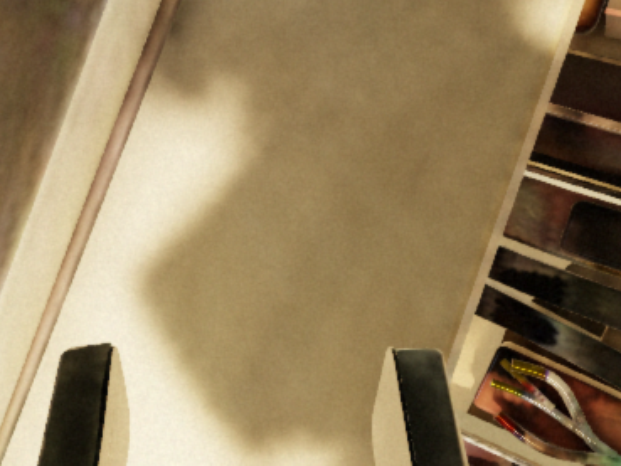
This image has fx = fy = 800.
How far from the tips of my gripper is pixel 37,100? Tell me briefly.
Straight-line range from the fingertips to pixel 37,100: 197mm.

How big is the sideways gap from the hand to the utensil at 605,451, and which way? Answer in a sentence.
Relative to the jaws, the side-to-side position of the utensil at 605,451 is 189mm to the right.

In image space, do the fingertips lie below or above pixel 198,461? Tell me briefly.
The fingertips appear above pixel 198,461 in the image.

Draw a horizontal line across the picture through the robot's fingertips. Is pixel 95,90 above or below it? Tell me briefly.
In the picture, pixel 95,90 is above the robot's fingertips.

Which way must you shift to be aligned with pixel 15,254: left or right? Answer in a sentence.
Measured against the claw, pixel 15,254 lies left.

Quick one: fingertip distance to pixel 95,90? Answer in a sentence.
From the end effector fingertips to pixel 95,90 it is 223mm.

